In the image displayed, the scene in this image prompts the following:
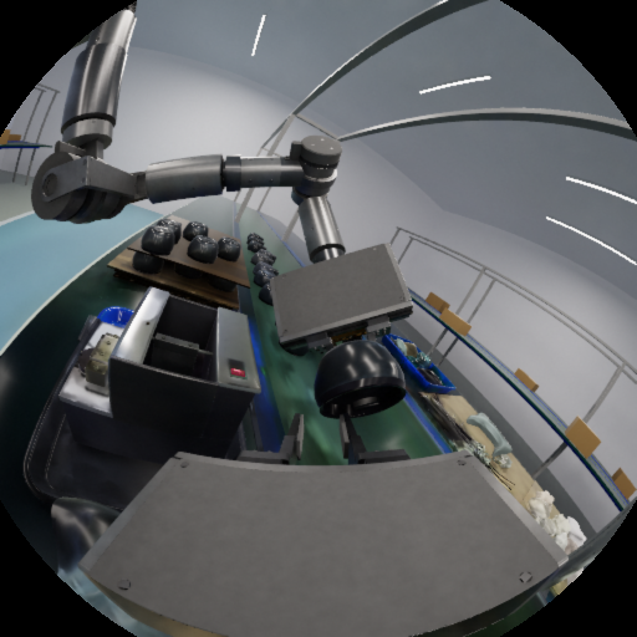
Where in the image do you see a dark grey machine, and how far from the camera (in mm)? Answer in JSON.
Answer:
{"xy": [122, 397], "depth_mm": 148}

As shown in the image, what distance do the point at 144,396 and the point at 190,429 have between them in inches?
2.12

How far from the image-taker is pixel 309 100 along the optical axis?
3.846 feet

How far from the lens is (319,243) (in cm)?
29.9

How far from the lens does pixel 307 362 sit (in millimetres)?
581

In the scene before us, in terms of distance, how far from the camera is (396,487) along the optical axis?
0.276 feet

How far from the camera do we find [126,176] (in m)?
0.218

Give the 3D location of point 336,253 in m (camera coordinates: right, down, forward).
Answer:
(0.022, -0.078, 0.296)

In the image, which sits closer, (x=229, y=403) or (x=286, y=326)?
(x=229, y=403)

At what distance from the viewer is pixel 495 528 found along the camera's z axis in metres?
0.049

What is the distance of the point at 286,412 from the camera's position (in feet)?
1.321

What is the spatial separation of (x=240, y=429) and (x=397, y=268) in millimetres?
275

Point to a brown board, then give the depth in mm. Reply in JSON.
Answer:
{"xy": [163, 279], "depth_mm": 485}

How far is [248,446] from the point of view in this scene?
301 mm

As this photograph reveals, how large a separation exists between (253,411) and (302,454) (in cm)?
10.1

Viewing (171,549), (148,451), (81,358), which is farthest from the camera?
(148,451)

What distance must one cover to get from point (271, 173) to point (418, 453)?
0.575 m

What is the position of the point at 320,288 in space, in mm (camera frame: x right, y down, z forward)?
(2, -34, 282)

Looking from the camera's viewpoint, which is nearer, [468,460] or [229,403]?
[468,460]
